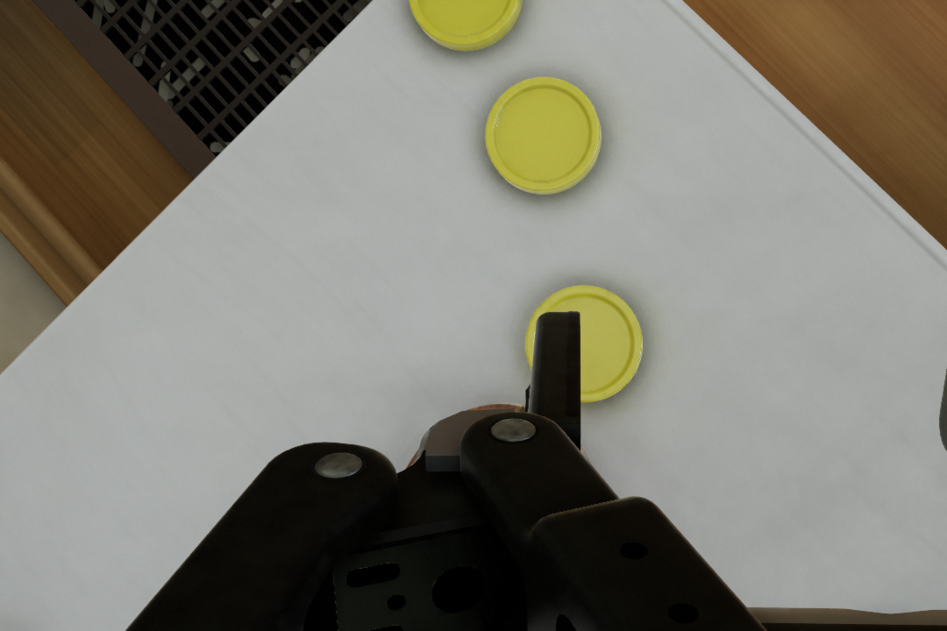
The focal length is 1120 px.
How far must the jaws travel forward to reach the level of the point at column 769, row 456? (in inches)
4.3 inches more.
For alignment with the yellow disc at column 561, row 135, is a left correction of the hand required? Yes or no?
Yes
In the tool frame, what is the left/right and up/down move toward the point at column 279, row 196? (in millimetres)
Go 114 millimetres to the left and 23 millimetres down.
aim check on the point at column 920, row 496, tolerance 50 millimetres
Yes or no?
No
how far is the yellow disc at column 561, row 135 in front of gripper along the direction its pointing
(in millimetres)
The yellow disc at column 561, row 135 is 149 millimetres ahead.
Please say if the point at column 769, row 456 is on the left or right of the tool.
I'm going with right.
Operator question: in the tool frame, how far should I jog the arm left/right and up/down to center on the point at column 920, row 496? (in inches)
The in-plane displacement from the gripper axis to the point at column 920, row 496 amounts to 2.5 inches to the right and 3.5 inches down.
